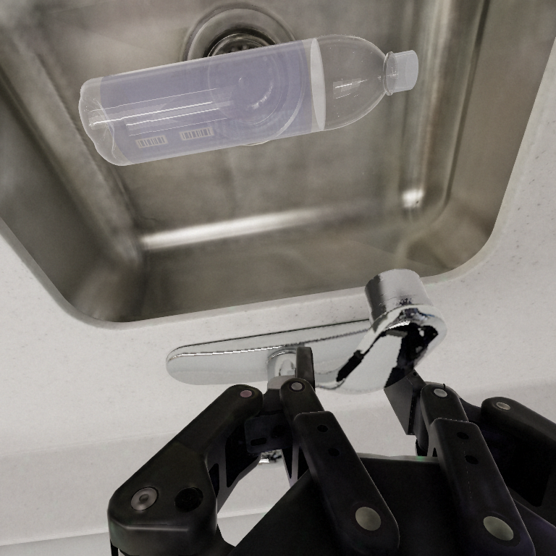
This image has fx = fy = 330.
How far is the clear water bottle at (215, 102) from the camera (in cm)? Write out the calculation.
True span ≈ 26.2 cm
Edges: (84, 127), (397, 69)
Span in pixels = √((397 - 84)² + (127 - 69)²) = 318 px
Depth = focal length · true span / span in pixels = 330 · 26.2 / 318 = 27.2 cm
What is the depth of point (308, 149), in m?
0.361
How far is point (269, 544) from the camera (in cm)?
6.6
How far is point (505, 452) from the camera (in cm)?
10.8
